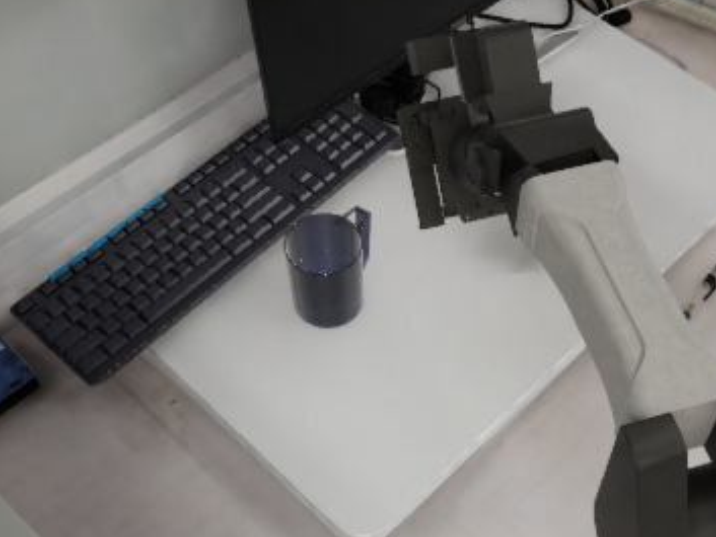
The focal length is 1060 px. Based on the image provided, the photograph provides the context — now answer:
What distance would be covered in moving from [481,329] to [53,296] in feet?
1.411

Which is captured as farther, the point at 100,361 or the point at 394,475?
the point at 100,361

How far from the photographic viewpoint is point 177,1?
1049 mm

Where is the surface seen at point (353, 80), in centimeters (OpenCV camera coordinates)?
(-0.4, -20.1, 113.9)

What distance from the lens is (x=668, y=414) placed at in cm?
54.1

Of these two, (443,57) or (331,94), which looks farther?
(331,94)

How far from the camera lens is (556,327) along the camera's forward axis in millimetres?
1063

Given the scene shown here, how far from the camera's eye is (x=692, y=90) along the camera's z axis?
1.261 meters

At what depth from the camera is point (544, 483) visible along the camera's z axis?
101.7cm

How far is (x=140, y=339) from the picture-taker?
1.054 m

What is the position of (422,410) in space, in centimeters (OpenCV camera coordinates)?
(6.2, 13.7, 101.1)

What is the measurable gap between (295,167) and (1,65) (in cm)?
33.2

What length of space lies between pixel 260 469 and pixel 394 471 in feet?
0.473

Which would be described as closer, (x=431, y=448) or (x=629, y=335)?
(x=629, y=335)

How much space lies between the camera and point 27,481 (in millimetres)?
1041

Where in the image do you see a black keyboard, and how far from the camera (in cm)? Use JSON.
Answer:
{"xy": [108, 321], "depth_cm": 106.3}

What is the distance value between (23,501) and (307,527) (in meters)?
0.272

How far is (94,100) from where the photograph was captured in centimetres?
105.0
